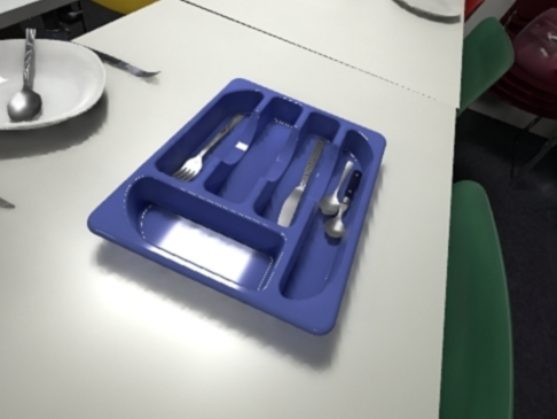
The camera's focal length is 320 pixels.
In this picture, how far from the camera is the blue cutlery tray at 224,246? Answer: 40.4 centimetres
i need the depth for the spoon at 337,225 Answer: 44.4 centimetres
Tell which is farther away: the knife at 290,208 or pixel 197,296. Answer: the knife at 290,208
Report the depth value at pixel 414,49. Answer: 83.5 centimetres
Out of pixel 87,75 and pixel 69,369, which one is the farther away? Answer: pixel 87,75
